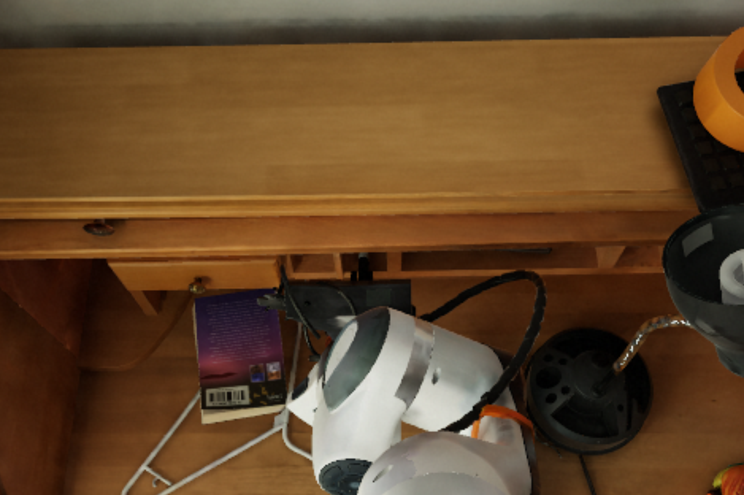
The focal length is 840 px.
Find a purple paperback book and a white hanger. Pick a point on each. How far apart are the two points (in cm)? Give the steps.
Purple paperback book: pixel (226, 348), depth: about 108.1 cm
White hanger: pixel (281, 418), depth: about 115.5 cm
Difference across the image: about 12.3 cm
Depth difference = 115.5 - 108.1 = 7.4 cm
Distance = sqrt(difference across the image^2 + depth difference^2) = sqrt(12.3^2 + 7.4^2) = 14.4 cm
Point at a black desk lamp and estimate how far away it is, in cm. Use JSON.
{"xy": [736, 297], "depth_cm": 71.0}
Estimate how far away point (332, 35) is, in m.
0.952
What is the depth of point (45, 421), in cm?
107.1
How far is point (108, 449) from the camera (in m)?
1.149
